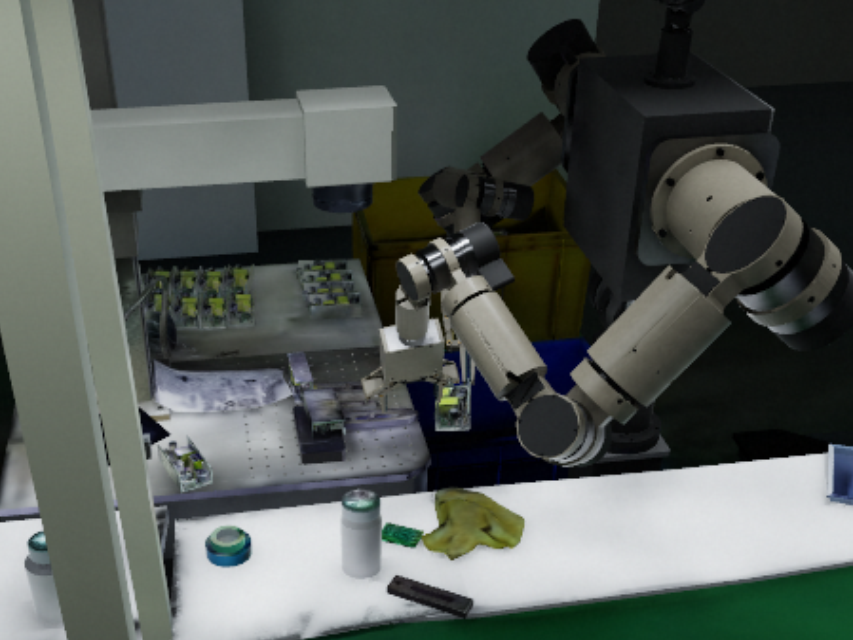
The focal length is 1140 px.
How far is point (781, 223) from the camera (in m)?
1.244
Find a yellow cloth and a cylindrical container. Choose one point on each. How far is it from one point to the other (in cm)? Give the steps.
Yellow cloth: at (462, 530), depth ≈ 163.9 cm
Cylindrical container: at (356, 540), depth ≈ 152.5 cm
Difference across the image ≈ 15.5 cm
Depth difference = 163.9 - 152.5 = 11.4 cm
Distance = √(difference across the image² + depth difference²) = √(15.5² + 11.4²) = 19.2 cm
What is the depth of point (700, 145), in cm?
146.8
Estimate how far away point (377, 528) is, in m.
1.525
